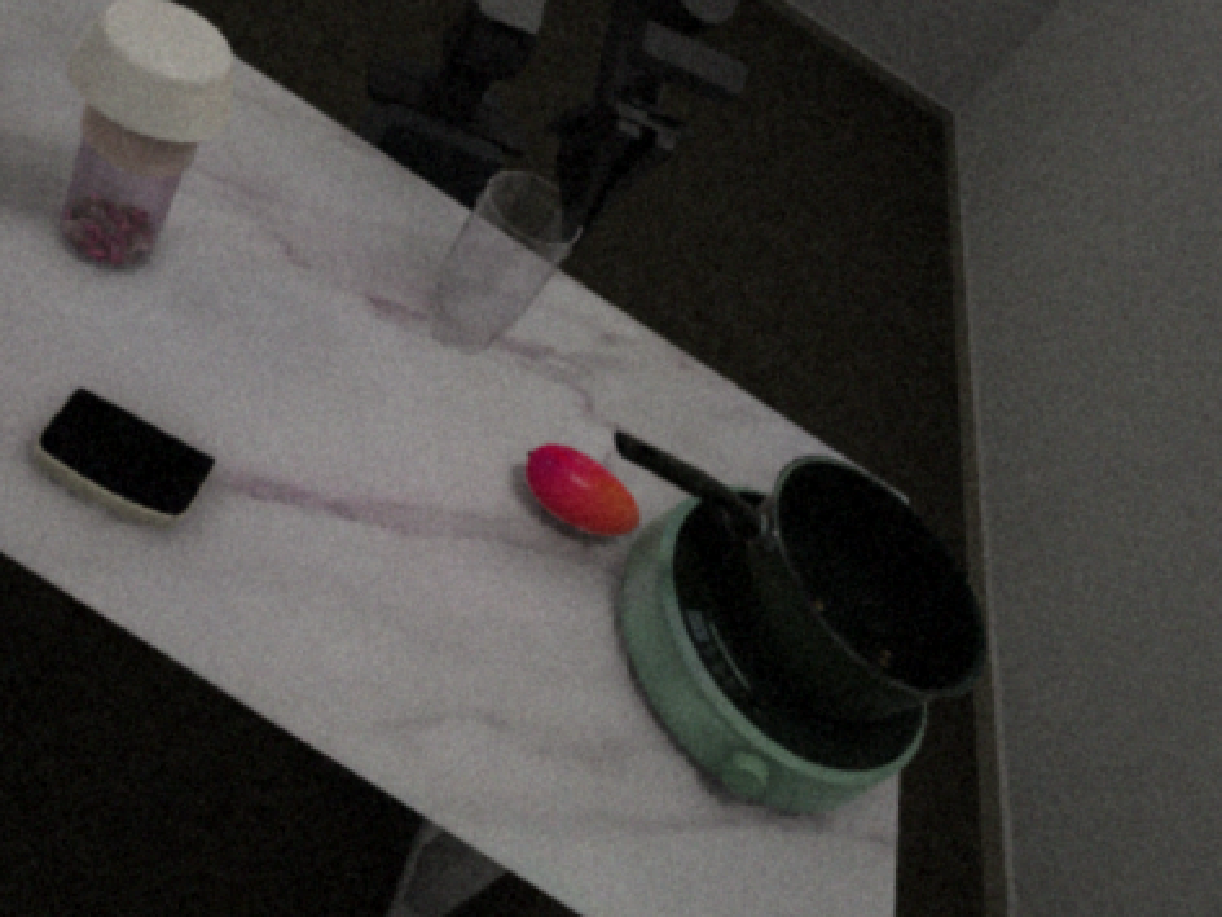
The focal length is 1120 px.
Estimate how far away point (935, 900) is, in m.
1.832
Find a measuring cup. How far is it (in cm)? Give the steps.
Position in the image: (516, 208)
Endpoints: (442, 346), (551, 183)
Span in the image = √((551 − 442)² + (346 − 183)²) = 196 px
True span ≈ 17.0 cm
Depth = focal length × true span / span in the image = 1120 × 17.0 / 196 = 97.1 cm
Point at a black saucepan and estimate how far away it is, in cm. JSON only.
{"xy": [886, 578], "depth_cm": 97.6}
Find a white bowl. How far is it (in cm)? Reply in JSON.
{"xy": [146, 79], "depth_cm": 77.0}
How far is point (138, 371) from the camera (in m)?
0.863
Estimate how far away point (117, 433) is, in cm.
79.1
